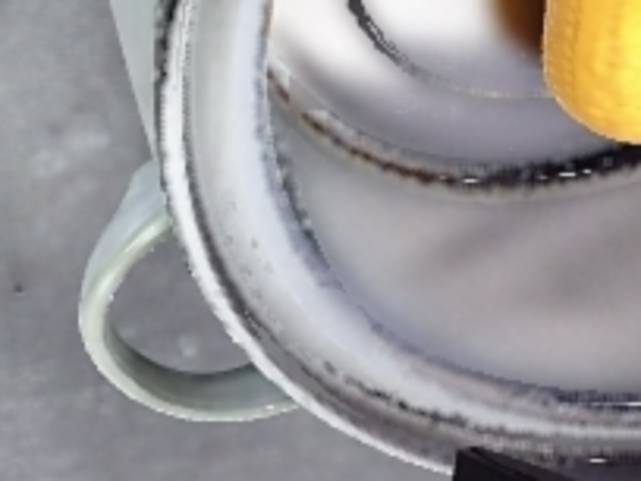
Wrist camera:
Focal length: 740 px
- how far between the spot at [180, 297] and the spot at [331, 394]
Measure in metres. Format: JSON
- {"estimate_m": 0.17}
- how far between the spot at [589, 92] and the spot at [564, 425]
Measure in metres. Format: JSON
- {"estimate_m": 0.08}
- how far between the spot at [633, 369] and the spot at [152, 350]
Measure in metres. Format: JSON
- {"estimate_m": 0.20}
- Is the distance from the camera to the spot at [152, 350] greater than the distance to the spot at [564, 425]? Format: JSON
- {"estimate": true}
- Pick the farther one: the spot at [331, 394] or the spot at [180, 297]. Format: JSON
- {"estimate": "spot at [180, 297]"}
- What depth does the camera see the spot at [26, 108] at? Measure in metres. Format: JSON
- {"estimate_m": 0.25}
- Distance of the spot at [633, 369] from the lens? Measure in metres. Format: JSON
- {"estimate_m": 0.22}
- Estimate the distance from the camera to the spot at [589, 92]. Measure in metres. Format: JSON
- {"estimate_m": 0.21}
